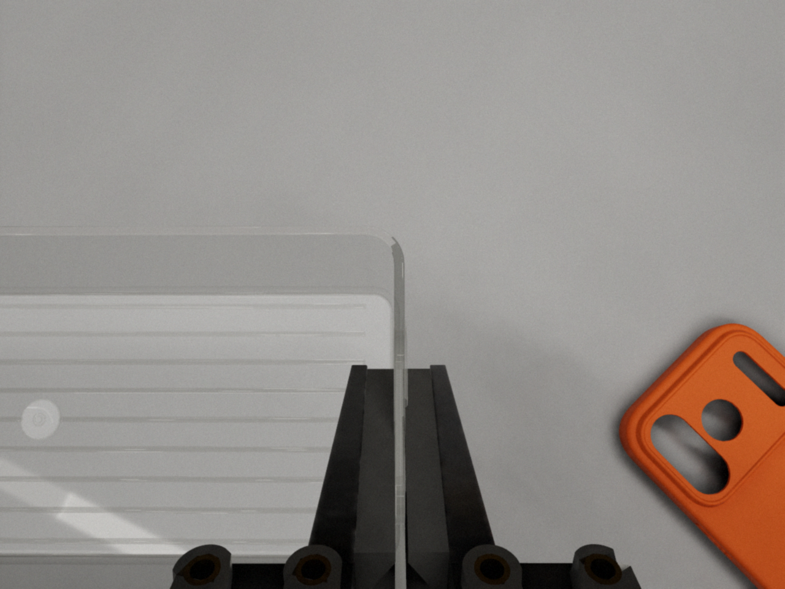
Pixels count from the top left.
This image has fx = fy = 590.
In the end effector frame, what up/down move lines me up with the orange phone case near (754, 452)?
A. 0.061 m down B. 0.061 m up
A
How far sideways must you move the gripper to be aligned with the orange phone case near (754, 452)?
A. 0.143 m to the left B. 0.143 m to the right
B
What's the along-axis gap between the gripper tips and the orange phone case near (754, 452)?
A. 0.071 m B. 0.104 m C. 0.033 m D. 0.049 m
D
